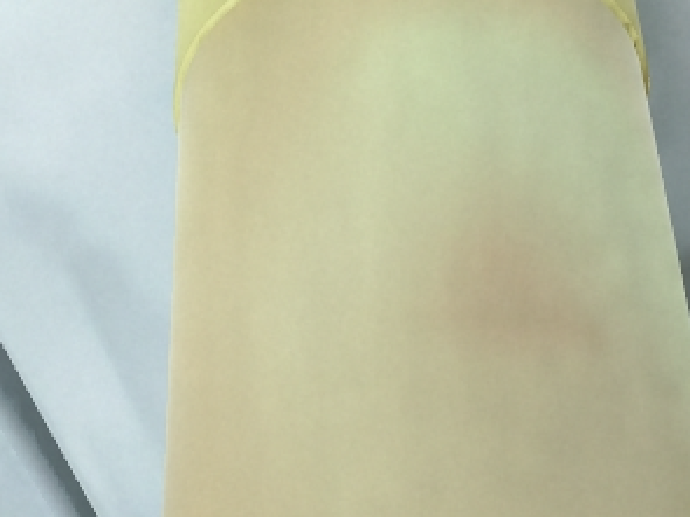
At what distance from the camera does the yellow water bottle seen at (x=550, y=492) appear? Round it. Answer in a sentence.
The depth is 24 cm.
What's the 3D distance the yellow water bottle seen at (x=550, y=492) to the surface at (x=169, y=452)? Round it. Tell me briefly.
Roughly 7 cm in a straight line.
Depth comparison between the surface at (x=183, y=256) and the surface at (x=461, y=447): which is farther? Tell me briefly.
Looks like the surface at (x=183, y=256).
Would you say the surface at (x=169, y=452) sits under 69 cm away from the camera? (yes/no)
yes
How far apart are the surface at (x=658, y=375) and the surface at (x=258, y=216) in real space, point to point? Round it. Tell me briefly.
About 7 cm apart.
